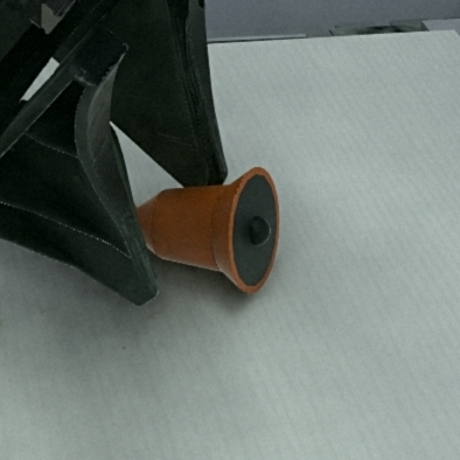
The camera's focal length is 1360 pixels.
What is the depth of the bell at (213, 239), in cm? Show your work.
Real span ≈ 4.8 cm
Endpoints: (155, 254), (278, 224)
Span in pixels = sqrt((278 - 155)^2 + (254 - 224)^2) = 127 px
Distance = focal length * real span / span in pixels = 1360 * 4.8 / 127 = 51.4 cm
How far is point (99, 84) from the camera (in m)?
0.37
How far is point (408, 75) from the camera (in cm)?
63.5
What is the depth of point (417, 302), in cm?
50.1
